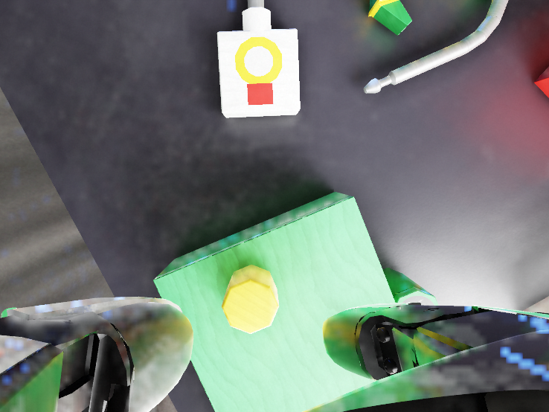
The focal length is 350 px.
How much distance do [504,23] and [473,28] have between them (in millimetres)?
15

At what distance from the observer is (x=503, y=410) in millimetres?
23

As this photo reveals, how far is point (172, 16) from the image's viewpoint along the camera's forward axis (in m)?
0.156

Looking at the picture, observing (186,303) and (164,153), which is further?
(164,153)

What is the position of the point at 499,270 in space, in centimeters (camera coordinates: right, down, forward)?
(11.2, 3.2, 17.3)

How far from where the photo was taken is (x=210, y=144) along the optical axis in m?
0.162

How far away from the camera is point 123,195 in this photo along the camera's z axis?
0.535 feet

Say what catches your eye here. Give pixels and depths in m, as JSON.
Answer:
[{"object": "white block", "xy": [271, 63], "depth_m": 0.148}]

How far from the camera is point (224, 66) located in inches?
5.80

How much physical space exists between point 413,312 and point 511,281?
0.432 feet

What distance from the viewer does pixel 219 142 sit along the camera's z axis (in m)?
0.162

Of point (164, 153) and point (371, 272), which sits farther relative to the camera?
point (164, 153)

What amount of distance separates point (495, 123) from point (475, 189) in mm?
32

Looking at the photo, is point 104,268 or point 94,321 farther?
point 104,268

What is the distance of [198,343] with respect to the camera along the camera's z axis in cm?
13.6

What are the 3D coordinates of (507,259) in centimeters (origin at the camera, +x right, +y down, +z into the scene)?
(11.6, 2.7, 17.3)

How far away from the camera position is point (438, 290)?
17.3cm

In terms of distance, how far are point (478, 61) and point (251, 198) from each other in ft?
0.406
